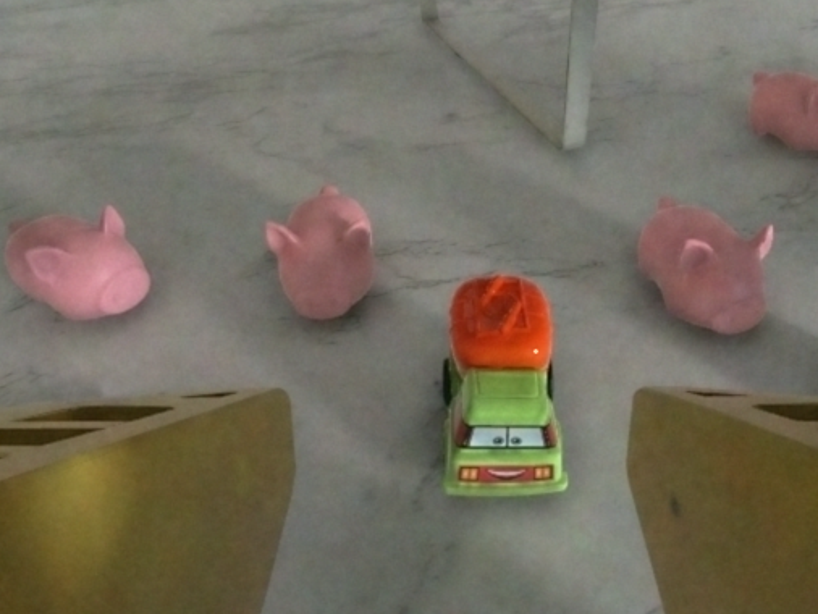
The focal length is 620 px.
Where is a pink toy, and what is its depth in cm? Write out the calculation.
Position in the image: (113, 270)
Edge pixels: (69, 216), (85, 319)
Apparent size = √((85 − 69)² + (319 − 216)²) = 104 px
True size ≈ 3.6 cm
Distance from the camera = focal length × true size ÷ apparent size = 620 × 3.6 ÷ 104 = 21.5 cm
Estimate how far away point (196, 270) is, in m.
0.228
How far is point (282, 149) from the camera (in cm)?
29.8
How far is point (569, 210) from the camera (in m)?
0.250
